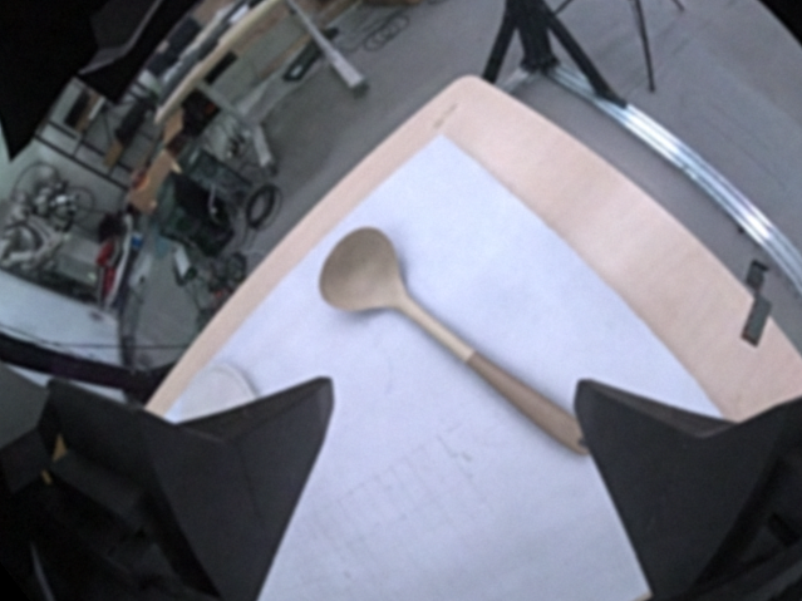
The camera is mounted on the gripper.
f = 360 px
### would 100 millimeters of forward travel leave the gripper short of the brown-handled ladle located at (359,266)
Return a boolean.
true

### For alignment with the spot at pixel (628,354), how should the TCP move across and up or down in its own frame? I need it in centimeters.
15.0 centimeters right; 5.3 centimeters down

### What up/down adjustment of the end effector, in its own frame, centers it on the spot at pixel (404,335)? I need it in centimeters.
5.9 centimeters down

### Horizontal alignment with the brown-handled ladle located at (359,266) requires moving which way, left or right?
left

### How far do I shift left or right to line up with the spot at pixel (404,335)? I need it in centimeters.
3.6 centimeters left

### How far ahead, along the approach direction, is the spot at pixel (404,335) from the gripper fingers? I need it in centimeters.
23.0 centimeters

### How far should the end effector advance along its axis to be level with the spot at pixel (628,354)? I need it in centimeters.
14.9 centimeters

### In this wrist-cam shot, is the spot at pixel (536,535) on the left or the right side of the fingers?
right

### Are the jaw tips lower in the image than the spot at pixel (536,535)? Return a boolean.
false

